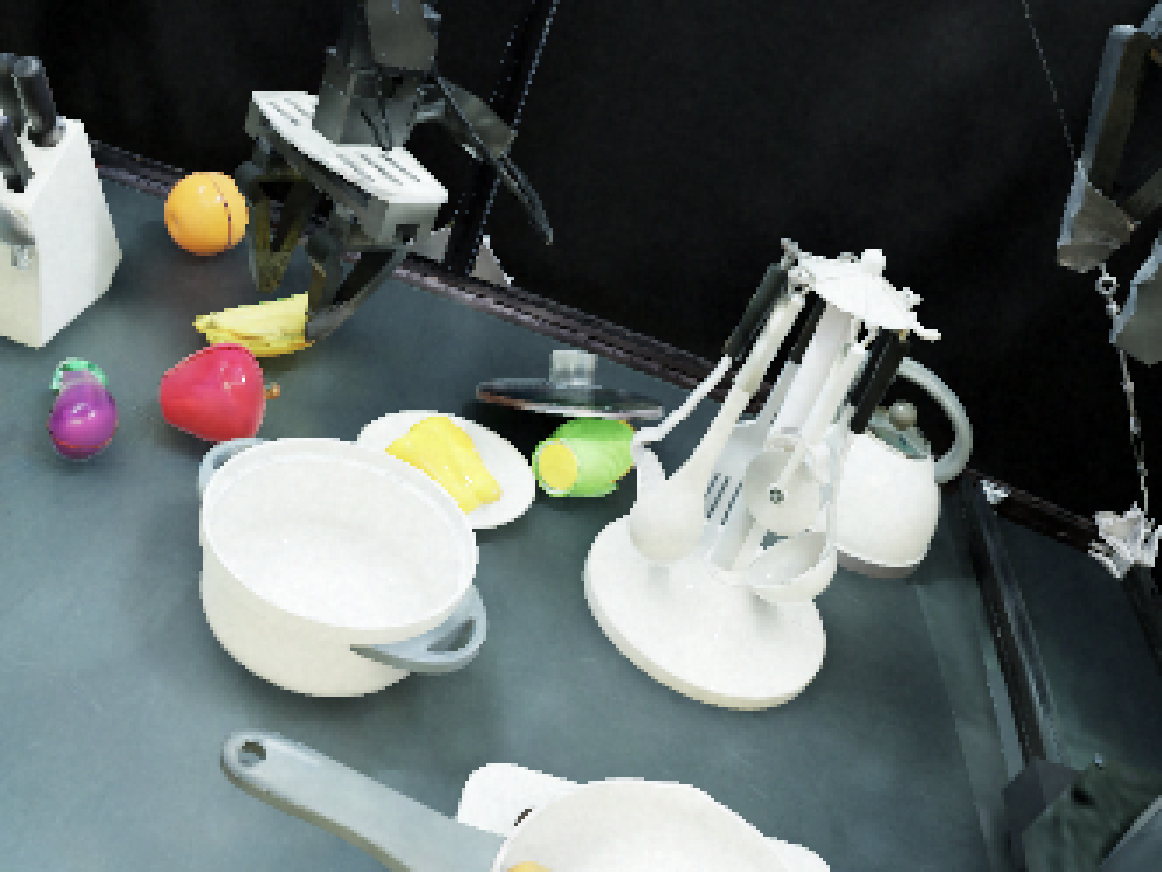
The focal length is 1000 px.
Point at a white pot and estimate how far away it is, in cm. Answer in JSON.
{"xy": [306, 516], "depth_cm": 47.0}
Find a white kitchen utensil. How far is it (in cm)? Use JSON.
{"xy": [778, 502], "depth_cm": 43.2}
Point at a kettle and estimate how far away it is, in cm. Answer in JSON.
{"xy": [904, 502], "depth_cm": 56.6}
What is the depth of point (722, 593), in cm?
48.4
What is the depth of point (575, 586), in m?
0.503
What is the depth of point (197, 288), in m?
0.648
